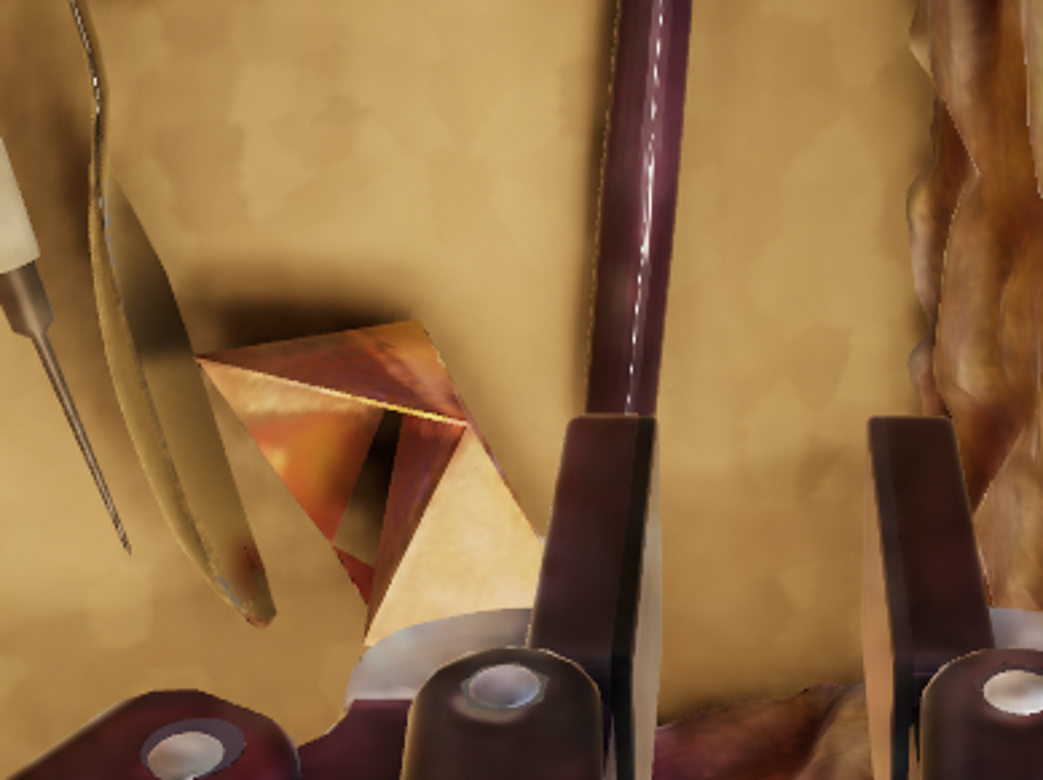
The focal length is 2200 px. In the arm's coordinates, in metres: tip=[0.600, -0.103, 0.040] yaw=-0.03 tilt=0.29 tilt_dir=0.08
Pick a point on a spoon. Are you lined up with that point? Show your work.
Spoon: pixel (138, 290)
Where the gripper would land: (541, 179)
Offset right in the picture: about -0.047 m
Offset up in the picture: about -0.006 m
Picture right, in the arm's axes = (cos(yaw), sin(yaw)) = (cos(-0.03), sin(-0.03)) = (1.000, -0.030)
Picture up, in the arm's axes = (-sin(yaw), cos(yaw)) = (0.030, 1.000)
Move = offset right * picture right + offset up * picture up = -0.047 * (1.000, -0.030) + (-0.006) * (0.030, 1.000) = (-0.047, -0.005) m
Goal = tip + move = (0.600, -0.103) + (-0.047, -0.005) = (0.553, -0.108) m
Length of the move = sqrt((-0.047)^2 + (-0.005)^2) = 0.047 m
Lined up (within 0.02 m)? 0.047 >= 0.02, so no
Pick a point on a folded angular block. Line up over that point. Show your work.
Folded angular block: pixel (449, 561)
Where the gripper would land: (541, 179)
Offset right in the picture: about -0.017 m
Offset up in the picture: about -0.036 m
Picture right, in the arm's axes = (cos(yaw), sin(yaw)) = (cos(-0.03), sin(-0.03)) = (1.000, -0.030)
Picture up, in the arm's axes = (-sin(yaw), cos(yaw)) = (0.030, 1.000)
Move = offset right * picture right + offset up * picture up = -0.017 * (1.000, -0.030) + (-0.036) * (0.030, 1.000) = (-0.018, -0.035) m
Goal = tip + move = (0.600, -0.103) + (-0.018, -0.035) = (0.582, -0.138) m
Length of the move = sqrt((-0.018)^2 + (-0.035)^2) = 0.039 m
Lined up already (within 0.02 m)? 0.039 >= 0.02, so no
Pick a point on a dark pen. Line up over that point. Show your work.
Dark pen: pixel (647, 1)
Where the gripper would land: (541, 179)
Offset right in the picture: about 0.011 m
Offset up in the picture: about 0.022 m
Picture right, in the arm's axes = (cos(yaw), sin(yaw)) = (cos(-0.03), sin(-0.03)) = (1.000, -0.030)
Picture up, in the arm's axes = (-sin(yaw), cos(yaw)) = (0.030, 1.000)
Move = offset right * picture right + offset up * picture up = 0.011 * (1.000, -0.030) + 0.022 * (0.030, 1.000) = (0.012, 0.022) m
Goal = tip + move = (0.600, -0.103) + (0.012, 0.022) = (0.612, -0.081) m
Length of the move = sqrt(0.012^2 + 0.022^2) = 0.025 m
Lined up already (within 0.02 m)? 0.025 >= 0.02, so no
